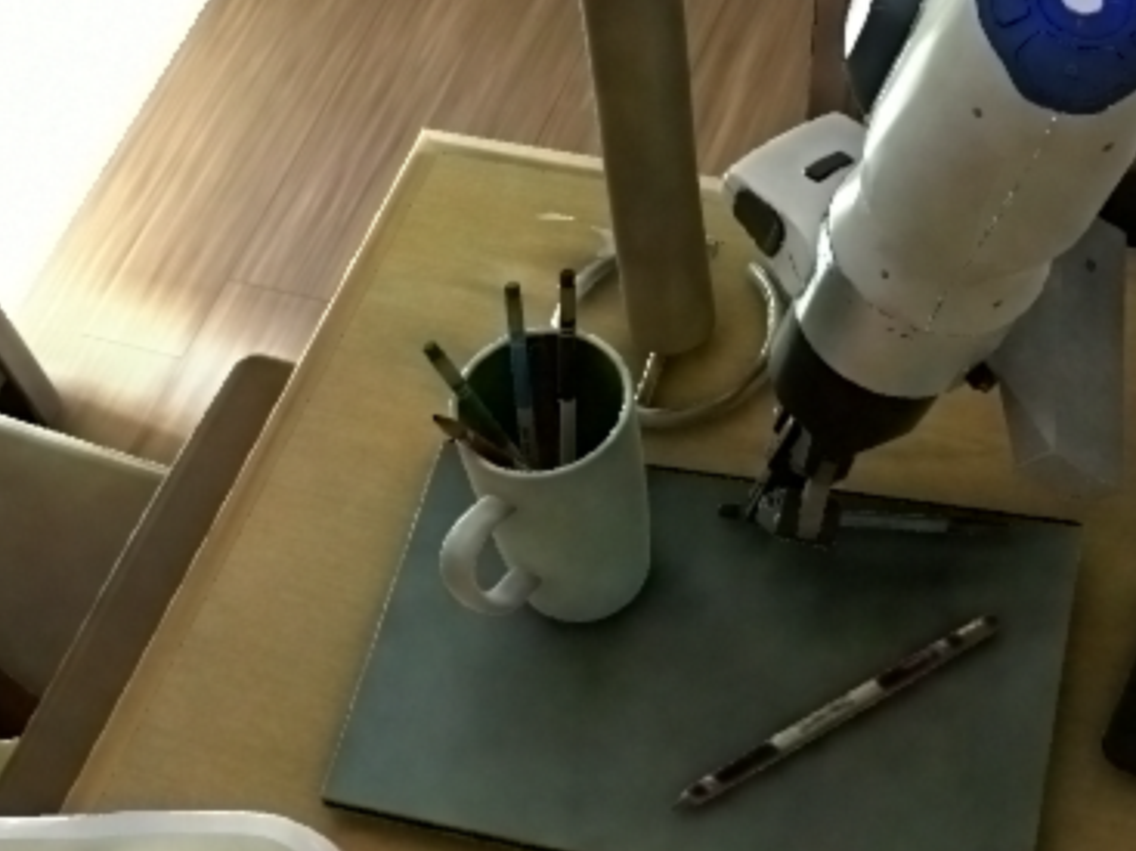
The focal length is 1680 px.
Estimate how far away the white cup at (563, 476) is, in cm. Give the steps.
Physical size ≈ 8.8 cm
Edge pixels: (467, 476), (646, 476)
Size in pixels = 646 - 467 = 179 px
Distance from the camera = focal length × physical size / size in pixels = 1680 × 8.8 / 179 = 82.6 cm
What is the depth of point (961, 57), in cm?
55.4
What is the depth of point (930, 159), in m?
0.581
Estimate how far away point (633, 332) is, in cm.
96.3
